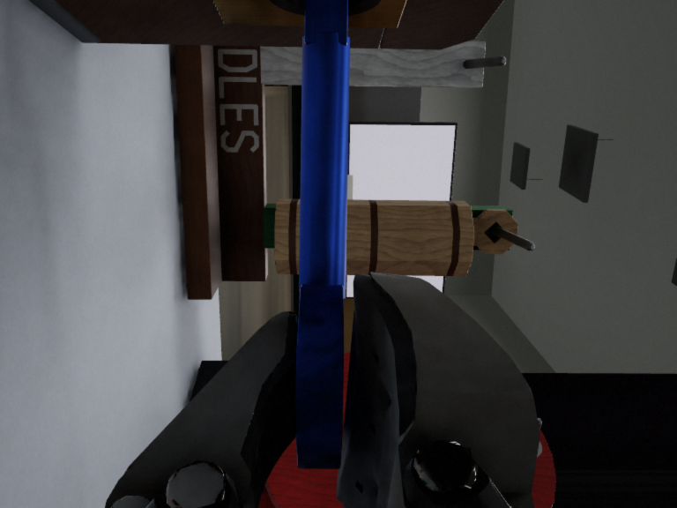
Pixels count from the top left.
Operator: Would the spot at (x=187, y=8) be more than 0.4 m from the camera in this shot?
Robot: no
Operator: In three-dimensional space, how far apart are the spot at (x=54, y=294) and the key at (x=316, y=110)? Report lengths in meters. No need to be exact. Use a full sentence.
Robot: The distance from the spot at (x=54, y=294) to the key at (x=316, y=110) is 0.12 m.
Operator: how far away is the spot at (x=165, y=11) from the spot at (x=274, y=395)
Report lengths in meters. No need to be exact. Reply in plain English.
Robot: Straight-line distance, the spot at (x=274, y=395) to the spot at (x=165, y=11): 0.12 m.
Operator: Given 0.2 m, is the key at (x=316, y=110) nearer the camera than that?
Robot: yes
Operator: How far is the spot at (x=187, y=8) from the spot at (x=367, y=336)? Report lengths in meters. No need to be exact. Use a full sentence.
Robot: A straight line from the spot at (x=187, y=8) to the spot at (x=367, y=336) would be 0.12 m long.
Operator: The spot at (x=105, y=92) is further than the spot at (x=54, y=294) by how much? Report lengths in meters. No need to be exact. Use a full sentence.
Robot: The depth of the spot at (x=105, y=92) exceeds that of the spot at (x=54, y=294) by 0.04 m.
